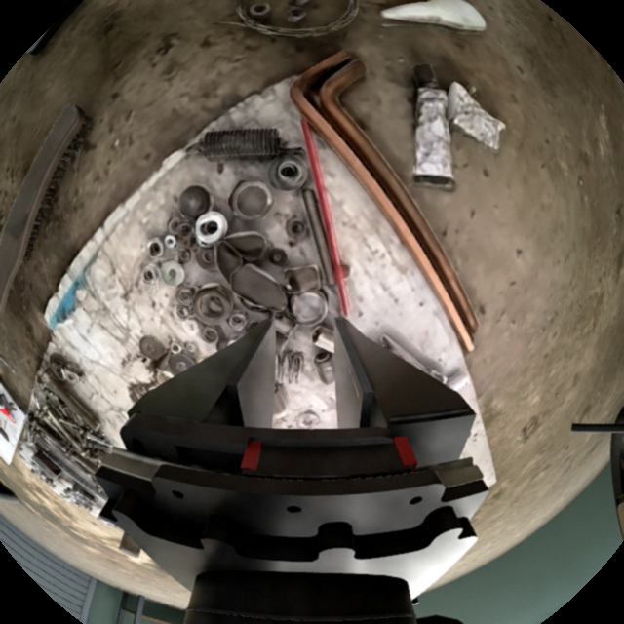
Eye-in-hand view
From this vantage point, how far off is point (522,101)? In cm, please.
Answer: 12.8 centimetres
Checking: how far is the short dark metal cylinder at (312,278) from my camera right now? In cm, please.
Answer: 15.6 centimetres
What's the z-distance of point (52,418) from the camera? In cm, please.
Answer: 18.7 centimetres
Need depth of the large hex key at (408,240) from the camera. In cm, please.
Answer: 15.5 centimetres
Between point (179,438) and point (36,316), which is further from where the shot was taken?
Answer: point (36,316)
Please estimate how far point (52,418) lies from the large hex key at (408,240). In cm, please.
Answer: 40.3 centimetres
